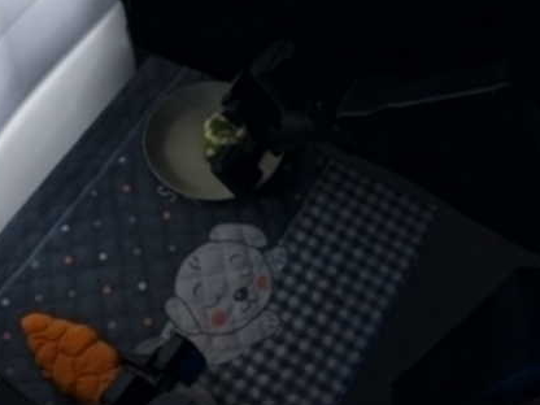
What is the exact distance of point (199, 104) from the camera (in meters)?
0.93

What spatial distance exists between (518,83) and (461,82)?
0.07m

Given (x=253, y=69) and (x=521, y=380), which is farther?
(x=521, y=380)

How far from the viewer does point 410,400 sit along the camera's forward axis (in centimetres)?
127.6

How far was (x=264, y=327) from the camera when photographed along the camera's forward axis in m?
0.79

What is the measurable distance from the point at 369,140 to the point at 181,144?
12.51 inches

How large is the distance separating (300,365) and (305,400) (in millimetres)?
45

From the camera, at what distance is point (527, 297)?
32.68 inches

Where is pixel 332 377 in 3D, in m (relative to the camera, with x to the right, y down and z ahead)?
(0.078, 0.214, 0.764)

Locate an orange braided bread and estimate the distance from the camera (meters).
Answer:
[83, 366], 0.707 meters

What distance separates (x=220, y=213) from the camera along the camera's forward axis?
0.86 metres

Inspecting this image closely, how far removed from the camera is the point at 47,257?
81.0 cm

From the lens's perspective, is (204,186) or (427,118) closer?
(427,118)

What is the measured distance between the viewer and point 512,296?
0.86 meters

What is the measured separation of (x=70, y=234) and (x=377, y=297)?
0.41m

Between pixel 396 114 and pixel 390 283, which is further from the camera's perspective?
pixel 390 283

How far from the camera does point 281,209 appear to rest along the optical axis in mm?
868

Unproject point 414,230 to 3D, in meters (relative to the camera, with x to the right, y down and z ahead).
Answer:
(0.199, 0.039, 0.868)
